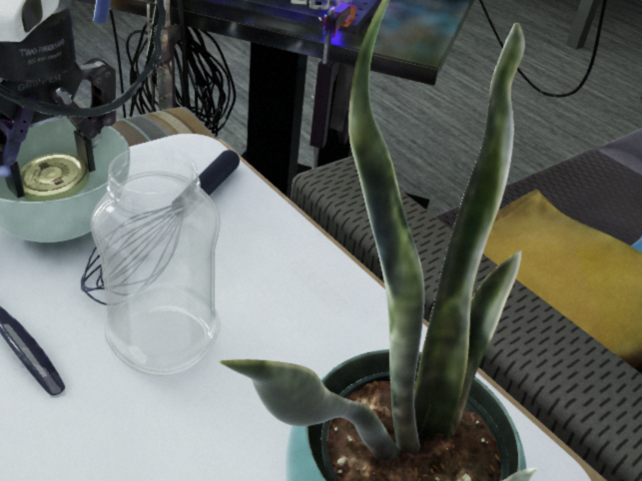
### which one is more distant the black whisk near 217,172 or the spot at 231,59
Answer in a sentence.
The spot at 231,59 is more distant.

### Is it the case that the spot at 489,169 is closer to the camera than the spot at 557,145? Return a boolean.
True

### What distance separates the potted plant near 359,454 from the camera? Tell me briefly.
Around 39.4 cm.

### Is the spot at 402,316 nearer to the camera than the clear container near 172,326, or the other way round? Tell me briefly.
The spot at 402,316, it seems.

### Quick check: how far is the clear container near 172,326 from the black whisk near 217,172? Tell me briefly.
Roughly 25.8 cm.

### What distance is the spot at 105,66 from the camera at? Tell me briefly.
Approximately 61.9 cm.

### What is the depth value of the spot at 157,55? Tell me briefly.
57.3 cm or so.

